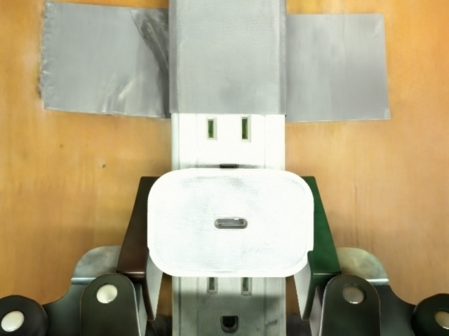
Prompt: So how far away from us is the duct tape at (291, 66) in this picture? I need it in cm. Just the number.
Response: 18.2

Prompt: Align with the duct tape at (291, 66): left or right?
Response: right

